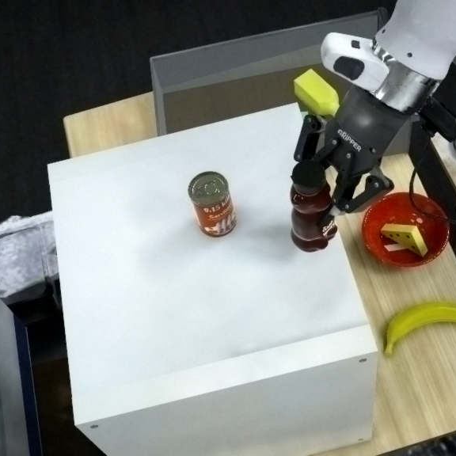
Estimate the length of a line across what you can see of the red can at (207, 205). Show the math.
Physical span ≈ 5.0 cm
Endpoints: (194, 210), (230, 198)
Apparent span = √((230 − 194)² + (210 − 198)²) = 38 px
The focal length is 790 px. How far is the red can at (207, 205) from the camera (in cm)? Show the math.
Distance from the camera = focal length × physical span ÷ apparent span = 790 × 5.0 ÷ 38 = 103.9 cm
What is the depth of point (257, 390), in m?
1.02
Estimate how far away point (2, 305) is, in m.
1.81
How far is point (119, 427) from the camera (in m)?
1.03
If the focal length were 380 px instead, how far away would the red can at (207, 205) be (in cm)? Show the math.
Distance from the camera = focal length × physical span ÷ apparent span = 380 × 5.0 ÷ 38 = 50.0 cm
